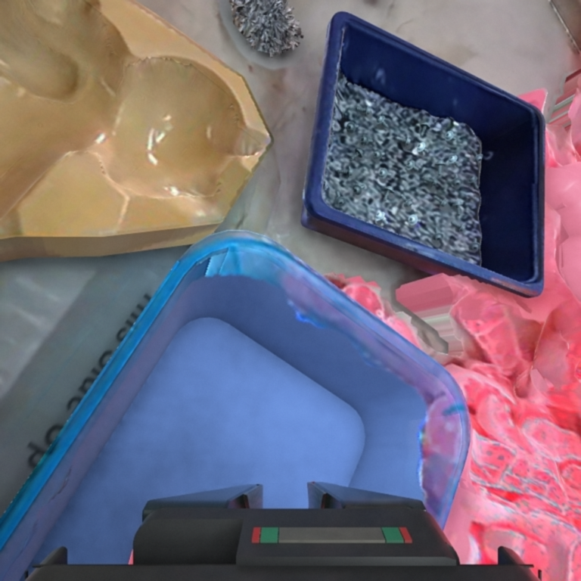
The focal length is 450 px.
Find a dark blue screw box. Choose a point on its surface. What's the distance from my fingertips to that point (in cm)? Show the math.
Where the fingertips would meet: at (286, 503), depth ≈ 18.1 cm
Dark blue screw box: at (507, 148), depth ≈ 35.3 cm
Forward = object depth - fingertip depth = 35.3 - 18.1 = 17.2 cm
Right of the fingertips ≈ 17.3 cm
Down from the fingertips ≈ -19.8 cm
Straight-line distance = sqrt(forward^2 + right^2 + down^2) = sqrt(17.2^2 + 17.3^2 + (-19.8)^2) = 31.4 cm
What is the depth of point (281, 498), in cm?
25.5
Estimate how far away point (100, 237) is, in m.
0.209
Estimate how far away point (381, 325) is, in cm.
23.4
